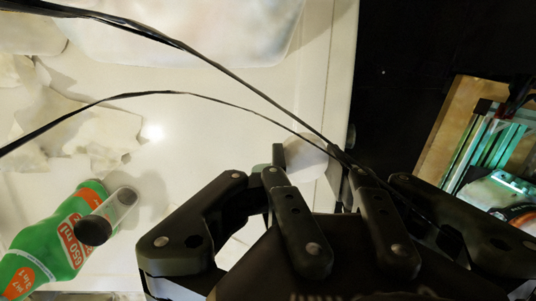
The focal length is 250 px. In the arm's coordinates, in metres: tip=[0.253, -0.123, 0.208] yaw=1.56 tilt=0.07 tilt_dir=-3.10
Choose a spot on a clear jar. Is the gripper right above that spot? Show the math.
Clear jar: pixel (111, 209)
Spot straight below the gripper: (280, 100)
Gap right in the image ≈ -0.261 m
Gap up in the image ≈ -0.167 m
Image right, in the arm's axes = (cos(yaw), sin(yaw)) = (cos(1.56), sin(1.56)) = (0.011, 1.000)
Image up, in the arm's axes = (-sin(yaw), cos(yaw)) = (-1.000, 0.011)
Move = gap right × image right + gap up × image up = -0.261 × (0.011, 1.000) + (-0.167) × (-1.000, 0.011) = (0.164, -0.263) m
New position = tip + move = (0.253, -0.123) + (0.164, -0.263) = (0.417, -0.386) m
Distance to move = √(0.164² + (-0.263)²) = 0.310 m
Lined up (within 0.02 m)? 0.310 ≥ 0.02, so no
